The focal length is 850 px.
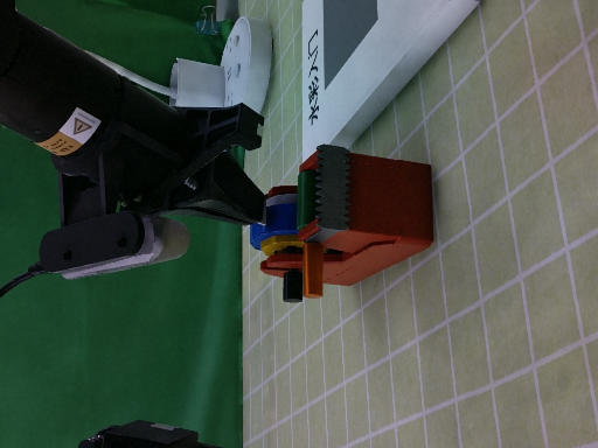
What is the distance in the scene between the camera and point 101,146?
0.457m

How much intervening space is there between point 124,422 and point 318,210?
0.446 meters

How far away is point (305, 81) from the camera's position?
775mm

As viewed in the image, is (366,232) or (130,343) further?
(130,343)

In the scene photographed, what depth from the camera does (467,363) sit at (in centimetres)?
49.2

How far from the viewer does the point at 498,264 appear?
0.475 m

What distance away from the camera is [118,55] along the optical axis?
1.019 meters

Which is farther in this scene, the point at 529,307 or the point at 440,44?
the point at 440,44

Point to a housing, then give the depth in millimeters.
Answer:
(381, 231), 533 millimeters

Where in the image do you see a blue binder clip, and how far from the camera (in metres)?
(210,27), 1.076 metres

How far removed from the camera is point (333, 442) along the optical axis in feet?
2.161

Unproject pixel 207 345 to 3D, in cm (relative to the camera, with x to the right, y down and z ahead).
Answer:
(-9.8, 13.1, 90.9)

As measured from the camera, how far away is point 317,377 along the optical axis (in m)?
0.706

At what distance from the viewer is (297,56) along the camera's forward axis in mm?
856

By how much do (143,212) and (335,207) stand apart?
117mm

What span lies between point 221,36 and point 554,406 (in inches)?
30.36

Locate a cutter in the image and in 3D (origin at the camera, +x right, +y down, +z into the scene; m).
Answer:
(334,180), at (0.022, -0.027, 0.527)

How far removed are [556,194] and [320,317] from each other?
318mm

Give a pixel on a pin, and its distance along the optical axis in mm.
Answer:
[313,268], 536 mm

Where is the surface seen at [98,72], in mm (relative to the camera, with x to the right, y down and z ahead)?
(-107, -81, 452)

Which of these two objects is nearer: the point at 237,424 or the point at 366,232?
the point at 366,232
